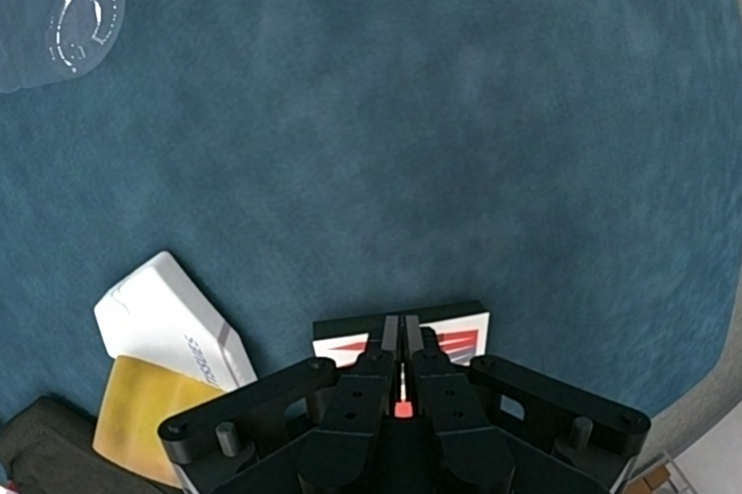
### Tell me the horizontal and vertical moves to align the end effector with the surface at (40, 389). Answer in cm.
31.5 cm to the left, 7.0 cm down

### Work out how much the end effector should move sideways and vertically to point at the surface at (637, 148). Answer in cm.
14.6 cm to the right, 9.6 cm up

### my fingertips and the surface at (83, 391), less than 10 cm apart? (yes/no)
no

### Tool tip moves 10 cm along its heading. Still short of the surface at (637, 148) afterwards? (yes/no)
no

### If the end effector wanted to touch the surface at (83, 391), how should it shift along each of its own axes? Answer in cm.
25.3 cm to the left, 6.7 cm down, 2.4 cm forward

